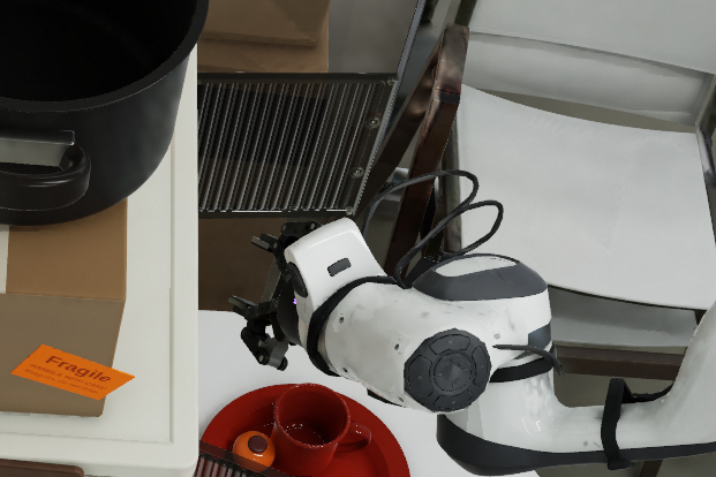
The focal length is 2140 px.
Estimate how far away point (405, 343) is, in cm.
166.9
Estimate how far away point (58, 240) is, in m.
1.509
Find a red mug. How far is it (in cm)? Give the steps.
Position in the image: (311, 406)
Edges: (290, 387), (330, 461)
Apparent span = sqrt((330 - 290)^2 + (461 - 387)^2) = 84 px
True span: about 10.3 cm
Distance from the camera = focal length * true span / apparent span = 2140 * 10.3 / 84 = 262.4 cm
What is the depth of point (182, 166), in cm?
176.9
